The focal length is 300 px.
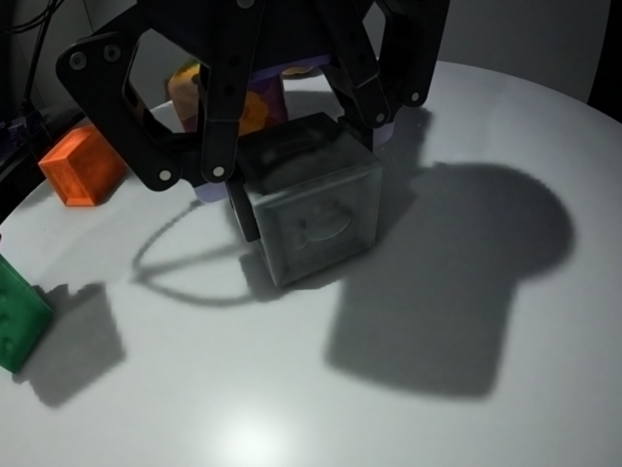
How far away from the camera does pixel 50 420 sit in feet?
0.319

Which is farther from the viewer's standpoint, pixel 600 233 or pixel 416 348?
pixel 600 233

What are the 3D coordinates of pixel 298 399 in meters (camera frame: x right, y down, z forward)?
(-0.005, 0.066, 0.109)

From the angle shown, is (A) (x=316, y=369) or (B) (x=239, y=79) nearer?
(B) (x=239, y=79)

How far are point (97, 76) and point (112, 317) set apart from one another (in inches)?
5.17

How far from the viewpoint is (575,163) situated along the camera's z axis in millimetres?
193

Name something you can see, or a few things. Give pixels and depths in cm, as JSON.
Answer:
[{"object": "grey block", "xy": [315, 178], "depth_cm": 11.5}, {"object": "orange block", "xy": [84, 167], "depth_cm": 20.0}]

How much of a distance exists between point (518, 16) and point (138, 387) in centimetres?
108.7

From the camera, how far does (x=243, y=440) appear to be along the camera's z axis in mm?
98

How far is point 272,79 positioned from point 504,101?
26.7cm

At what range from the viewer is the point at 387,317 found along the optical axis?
0.129m

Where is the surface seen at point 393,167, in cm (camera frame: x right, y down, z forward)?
(5.7, -4.6, 20.3)

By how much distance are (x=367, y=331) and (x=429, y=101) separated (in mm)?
253

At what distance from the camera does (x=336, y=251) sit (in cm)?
14.7

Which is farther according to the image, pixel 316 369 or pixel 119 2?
pixel 119 2

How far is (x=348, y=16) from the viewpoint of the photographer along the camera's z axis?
0.077 metres

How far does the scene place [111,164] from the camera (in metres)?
0.232

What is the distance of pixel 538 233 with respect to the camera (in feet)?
0.491
